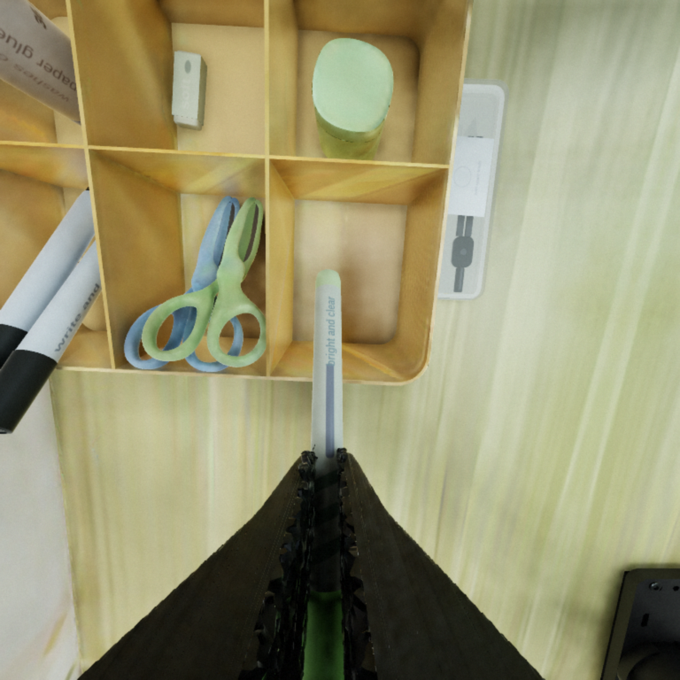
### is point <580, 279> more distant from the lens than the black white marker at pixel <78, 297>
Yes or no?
Yes

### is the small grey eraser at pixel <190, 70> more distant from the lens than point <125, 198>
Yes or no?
Yes

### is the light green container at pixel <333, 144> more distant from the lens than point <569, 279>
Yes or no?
No

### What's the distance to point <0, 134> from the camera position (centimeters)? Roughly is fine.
17 cm

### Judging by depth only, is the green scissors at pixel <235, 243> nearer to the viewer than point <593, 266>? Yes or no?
Yes

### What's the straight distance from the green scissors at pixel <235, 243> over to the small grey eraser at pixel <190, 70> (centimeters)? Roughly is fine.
12 cm

